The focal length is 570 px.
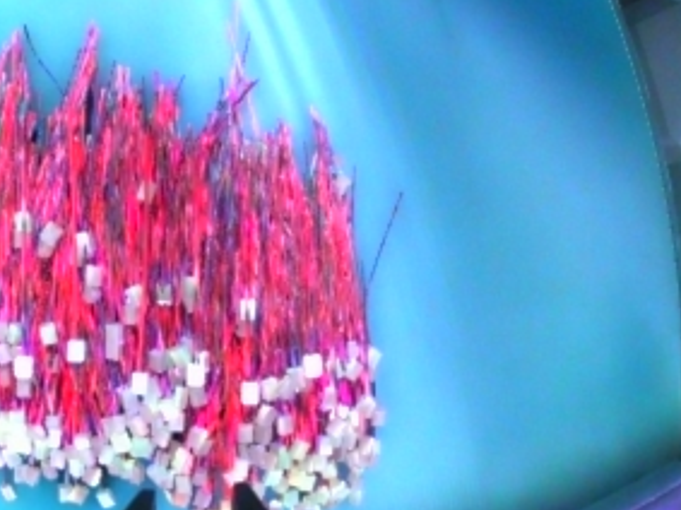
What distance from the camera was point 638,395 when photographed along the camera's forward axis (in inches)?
8.24

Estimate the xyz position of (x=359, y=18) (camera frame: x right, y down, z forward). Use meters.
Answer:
(0.009, -0.078, 0.179)

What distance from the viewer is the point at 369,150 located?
7.10 inches

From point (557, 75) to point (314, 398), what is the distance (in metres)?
0.144

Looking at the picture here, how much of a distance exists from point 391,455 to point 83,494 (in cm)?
10.4

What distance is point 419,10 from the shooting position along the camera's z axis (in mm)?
183

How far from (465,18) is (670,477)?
0.649 ft

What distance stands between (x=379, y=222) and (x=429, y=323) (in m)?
0.037

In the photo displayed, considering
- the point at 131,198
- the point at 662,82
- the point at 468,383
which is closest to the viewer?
the point at 131,198

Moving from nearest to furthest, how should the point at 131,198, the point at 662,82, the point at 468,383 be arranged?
the point at 131,198 → the point at 468,383 → the point at 662,82

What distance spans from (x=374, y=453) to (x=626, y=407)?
112 millimetres

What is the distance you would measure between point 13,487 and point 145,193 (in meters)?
0.113

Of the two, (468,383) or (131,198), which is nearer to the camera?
(131,198)

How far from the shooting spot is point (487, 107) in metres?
0.189

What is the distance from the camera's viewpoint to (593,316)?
0.662 ft

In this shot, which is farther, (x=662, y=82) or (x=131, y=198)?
(x=662, y=82)

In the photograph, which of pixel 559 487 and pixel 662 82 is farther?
pixel 662 82

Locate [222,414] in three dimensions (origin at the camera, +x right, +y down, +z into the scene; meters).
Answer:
(-0.037, 0.051, 0.172)

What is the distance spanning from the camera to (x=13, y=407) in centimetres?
14.6

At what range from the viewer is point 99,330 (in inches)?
6.01

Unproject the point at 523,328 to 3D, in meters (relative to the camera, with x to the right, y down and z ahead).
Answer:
(0.066, 0.025, 0.195)

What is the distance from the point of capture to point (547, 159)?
195mm

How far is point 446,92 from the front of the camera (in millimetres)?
186
